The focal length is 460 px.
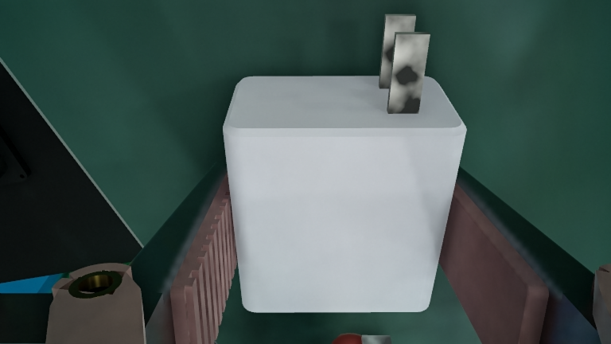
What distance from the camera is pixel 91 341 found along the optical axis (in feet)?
0.151

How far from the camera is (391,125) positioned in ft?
0.291

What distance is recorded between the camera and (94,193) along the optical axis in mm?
689

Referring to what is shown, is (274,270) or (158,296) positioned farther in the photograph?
(274,270)

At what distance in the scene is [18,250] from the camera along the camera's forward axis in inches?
29.69

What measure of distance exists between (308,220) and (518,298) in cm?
4.4

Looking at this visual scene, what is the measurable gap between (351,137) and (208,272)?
0.036 m

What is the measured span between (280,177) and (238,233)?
0.018 m

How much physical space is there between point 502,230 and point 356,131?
0.032m

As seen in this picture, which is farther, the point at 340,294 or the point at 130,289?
the point at 340,294

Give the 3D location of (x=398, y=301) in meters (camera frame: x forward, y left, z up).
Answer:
(0.113, -0.023, -0.032)

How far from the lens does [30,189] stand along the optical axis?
26.95 inches

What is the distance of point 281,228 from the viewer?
0.328 feet

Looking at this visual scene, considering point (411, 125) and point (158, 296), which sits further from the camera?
point (411, 125)

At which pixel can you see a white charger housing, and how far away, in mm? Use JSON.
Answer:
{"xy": [369, 143], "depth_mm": 88}

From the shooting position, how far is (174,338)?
68 millimetres

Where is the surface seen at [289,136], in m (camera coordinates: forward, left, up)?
(0.087, 0.003, 0.007)

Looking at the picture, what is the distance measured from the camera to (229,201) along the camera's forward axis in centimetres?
9.8
